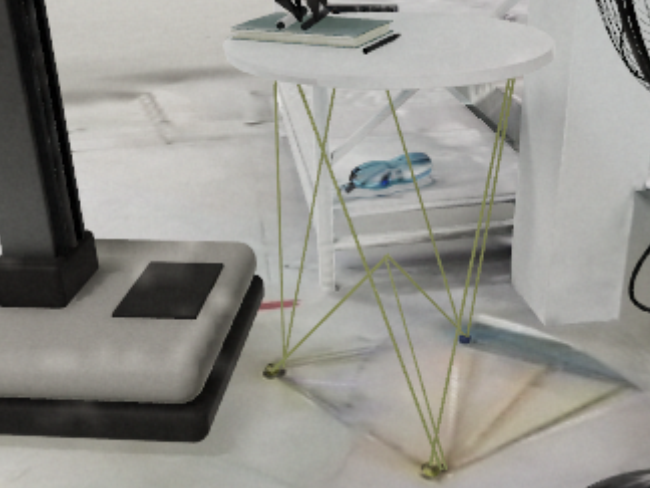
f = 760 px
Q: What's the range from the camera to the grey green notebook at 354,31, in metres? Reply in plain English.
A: Looking through the camera, the grey green notebook at 354,31 is about 1.11 metres away.
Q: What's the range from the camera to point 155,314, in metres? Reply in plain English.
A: Looking through the camera, point 155,314 is about 1.34 metres away.
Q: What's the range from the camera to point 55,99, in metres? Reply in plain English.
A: Looking through the camera, point 55,99 is about 1.32 metres away.
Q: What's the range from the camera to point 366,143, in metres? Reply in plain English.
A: Looking through the camera, point 366,143 is about 2.19 metres away.
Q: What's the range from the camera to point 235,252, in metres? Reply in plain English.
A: Looking through the camera, point 235,252 is about 1.56 metres away.
